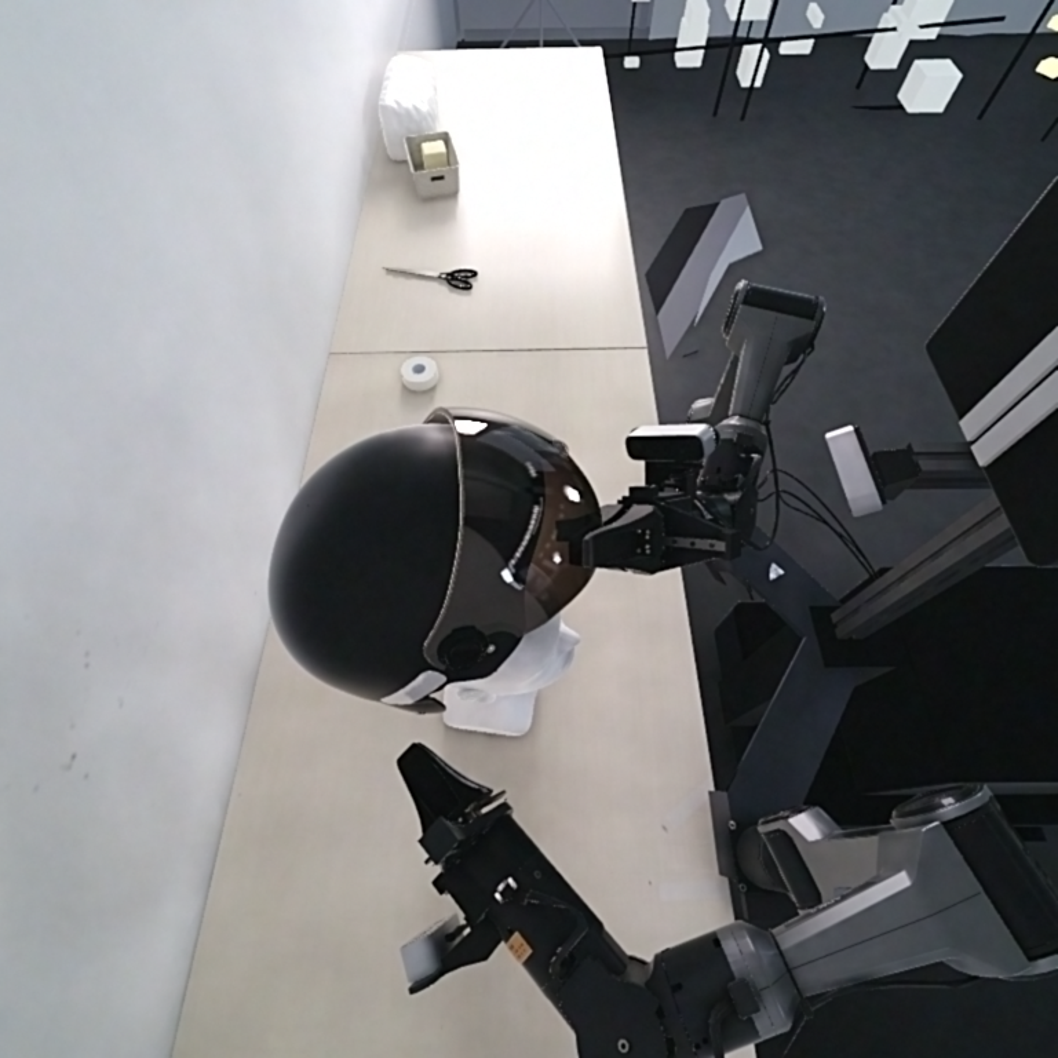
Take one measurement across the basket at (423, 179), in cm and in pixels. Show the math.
Real size ≈ 12.8 cm
Edges: (410, 170), (458, 158)
Apparent size = √((458 − 410)² + (170 − 158)²) = 49 px
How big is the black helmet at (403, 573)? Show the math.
Real size ≈ 24.5 cm
Edges: (303, 668), (552, 434)
Apparent size = √((552 − 303)² + (668 − 434)²) = 342 px
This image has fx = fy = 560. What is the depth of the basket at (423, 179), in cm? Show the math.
Distance = focal length × real size ÷ apparent size = 560 × 12.8 ÷ 49 = 146.3 cm
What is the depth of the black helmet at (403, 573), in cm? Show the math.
Distance = focal length × real size ÷ apparent size = 560 × 24.5 ÷ 342 = 40.1 cm
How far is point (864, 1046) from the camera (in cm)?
121.6
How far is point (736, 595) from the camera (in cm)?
172.6
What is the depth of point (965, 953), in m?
0.325
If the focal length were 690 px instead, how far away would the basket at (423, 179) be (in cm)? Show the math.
Distance = focal length × real size ÷ apparent size = 690 × 12.8 ÷ 49 = 180.2 cm
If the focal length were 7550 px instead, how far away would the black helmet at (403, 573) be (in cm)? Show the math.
Distance = focal length × real size ÷ apparent size = 7550 × 24.5 ÷ 342 = 540.9 cm
